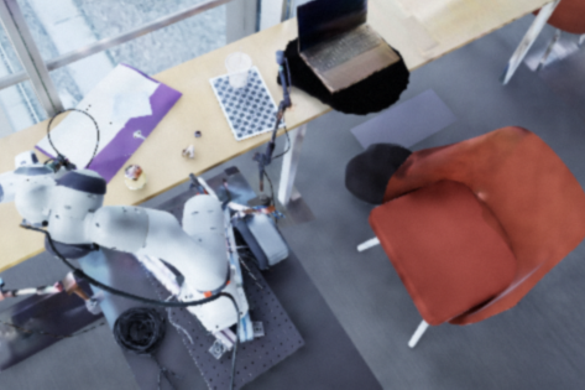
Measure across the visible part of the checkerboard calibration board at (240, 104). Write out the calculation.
Real size ~ 20.4 cm
Endpoints: (222, 113), (269, 91)
Size in pixels = sqrt((269 - 222)**2 + (113 - 91)**2) = 52 px
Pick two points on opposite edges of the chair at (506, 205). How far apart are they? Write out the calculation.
Real size ~ 74.5 cm
Endpoints: (393, 267), (569, 172)
Size in pixels = sqrt((569 - 393)**2 + (267 - 172)**2) = 200 px
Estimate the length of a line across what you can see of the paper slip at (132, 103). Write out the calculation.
Real size ~ 14.7 cm
Endpoints: (109, 107), (149, 101)
Size in pixels = sqrt((149 - 109)**2 + (107 - 101)**2) = 40 px
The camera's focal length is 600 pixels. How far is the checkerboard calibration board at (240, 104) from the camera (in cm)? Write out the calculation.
Distance = focal length * real size / size in pixels = 600 * 20.4 / 52 = 235.4 cm
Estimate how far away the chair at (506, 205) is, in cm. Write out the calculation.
Distance = focal length * real size / size in pixels = 600 * 74.5 / 200 = 223.5 cm
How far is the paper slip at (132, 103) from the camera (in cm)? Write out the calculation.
Distance = focal length * real size / size in pixels = 600 * 14.7 / 40 = 220.5 cm
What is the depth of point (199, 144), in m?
2.16
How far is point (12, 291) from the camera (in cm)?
166.1
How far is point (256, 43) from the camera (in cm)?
242.6
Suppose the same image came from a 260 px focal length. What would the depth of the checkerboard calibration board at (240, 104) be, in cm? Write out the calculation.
Distance = focal length * real size / size in pixels = 260 * 20.4 / 52 = 102.0 cm
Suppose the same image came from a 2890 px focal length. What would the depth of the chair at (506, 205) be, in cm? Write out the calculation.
Distance = focal length * real size / size in pixels = 2890 * 74.5 / 200 = 1076.5 cm
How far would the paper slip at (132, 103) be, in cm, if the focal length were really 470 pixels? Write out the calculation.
Distance = focal length * real size / size in pixels = 470 * 14.7 / 40 = 172.7 cm
